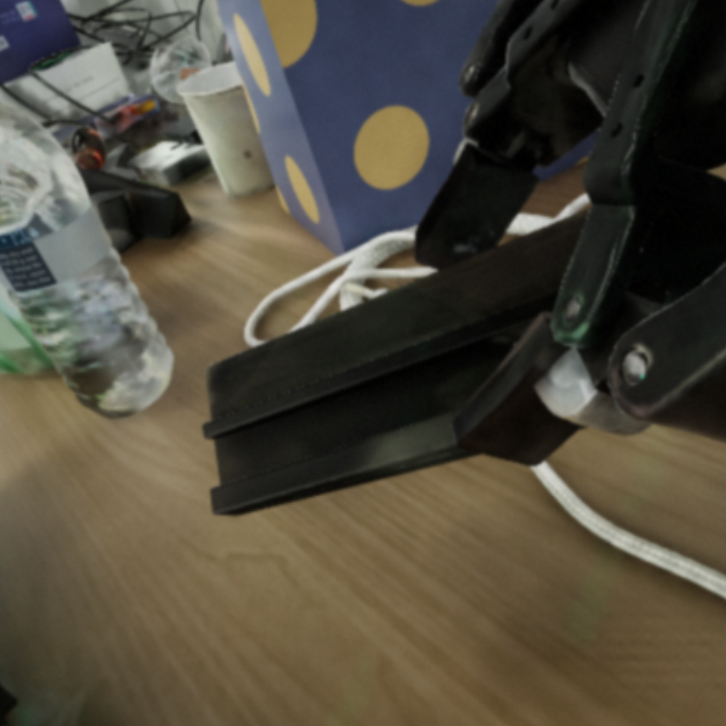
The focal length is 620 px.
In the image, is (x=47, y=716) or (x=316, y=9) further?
(x=316, y=9)

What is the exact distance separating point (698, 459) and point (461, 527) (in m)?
0.091

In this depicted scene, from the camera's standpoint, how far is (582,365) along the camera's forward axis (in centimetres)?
11.4

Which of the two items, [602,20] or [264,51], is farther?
[264,51]

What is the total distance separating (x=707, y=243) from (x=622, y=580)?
0.478 ft

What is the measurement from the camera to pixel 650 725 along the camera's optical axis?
0.619 ft

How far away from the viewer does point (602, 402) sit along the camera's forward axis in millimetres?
111

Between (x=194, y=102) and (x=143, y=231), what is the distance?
0.135 m

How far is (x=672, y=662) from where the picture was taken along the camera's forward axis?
0.654 ft

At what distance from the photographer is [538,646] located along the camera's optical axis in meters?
0.211

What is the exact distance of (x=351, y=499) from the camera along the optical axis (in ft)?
0.899

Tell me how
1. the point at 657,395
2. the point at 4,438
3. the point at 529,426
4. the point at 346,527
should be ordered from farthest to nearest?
the point at 4,438
the point at 346,527
the point at 529,426
the point at 657,395

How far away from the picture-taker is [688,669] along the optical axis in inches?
7.75

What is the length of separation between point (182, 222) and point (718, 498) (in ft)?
1.600

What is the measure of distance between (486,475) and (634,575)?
0.064m

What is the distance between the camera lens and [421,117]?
1.279 feet

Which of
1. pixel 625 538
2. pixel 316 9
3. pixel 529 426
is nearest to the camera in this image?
pixel 529 426

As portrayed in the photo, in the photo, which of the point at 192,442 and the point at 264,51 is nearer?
the point at 192,442

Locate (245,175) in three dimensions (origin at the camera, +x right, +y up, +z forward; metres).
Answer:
(-0.115, 0.183, 0.580)

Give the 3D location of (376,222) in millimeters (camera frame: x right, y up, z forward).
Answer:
(7, 96, 416)

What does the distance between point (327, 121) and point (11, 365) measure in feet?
0.924

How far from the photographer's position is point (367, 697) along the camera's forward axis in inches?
8.29

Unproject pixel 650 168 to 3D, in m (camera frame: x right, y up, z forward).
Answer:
(0.045, 0.031, 0.101)
